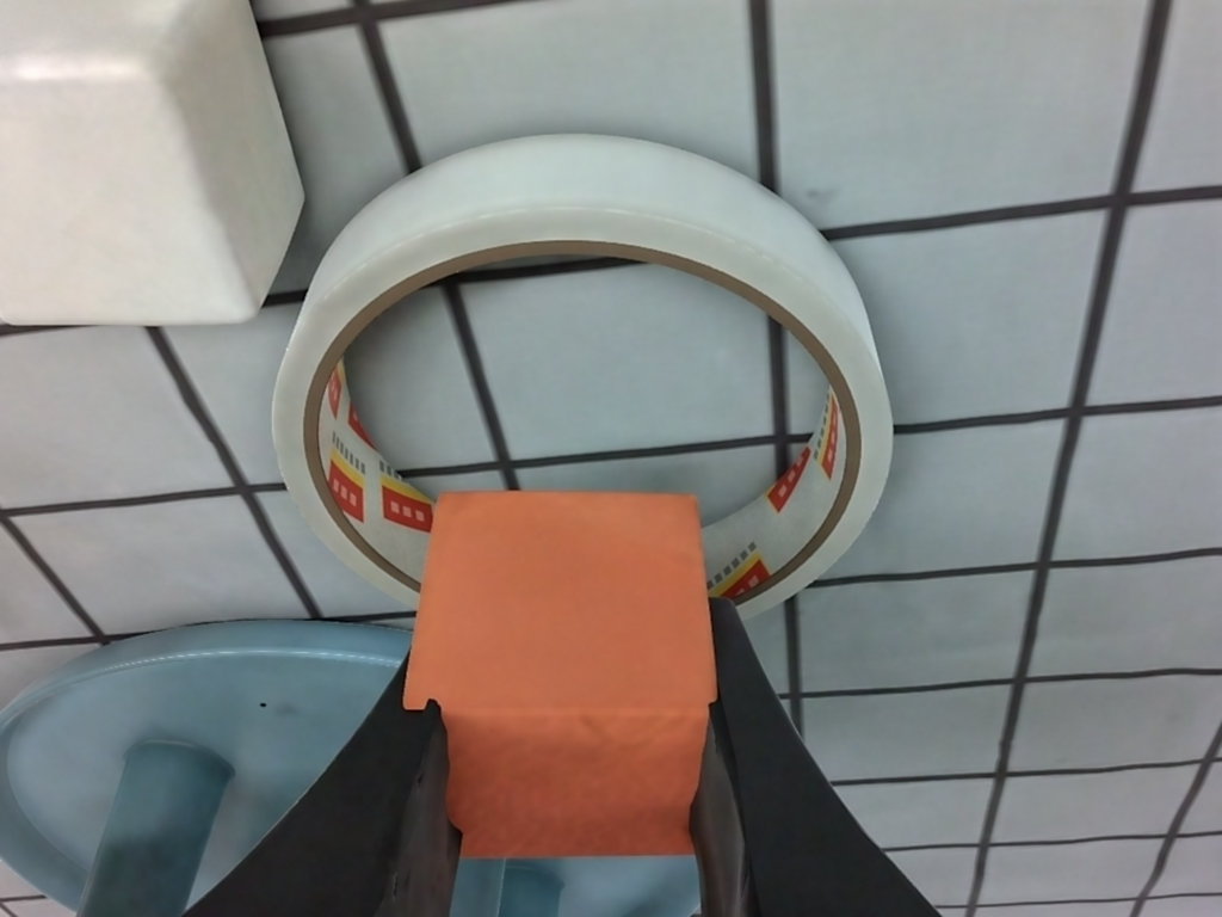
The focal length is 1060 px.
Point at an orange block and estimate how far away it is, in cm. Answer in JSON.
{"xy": [590, 620], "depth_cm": 12.4}
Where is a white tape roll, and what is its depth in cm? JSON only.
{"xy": [432, 214], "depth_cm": 13.1}
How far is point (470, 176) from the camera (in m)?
0.134
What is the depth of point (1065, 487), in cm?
18.4
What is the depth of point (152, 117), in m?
0.107
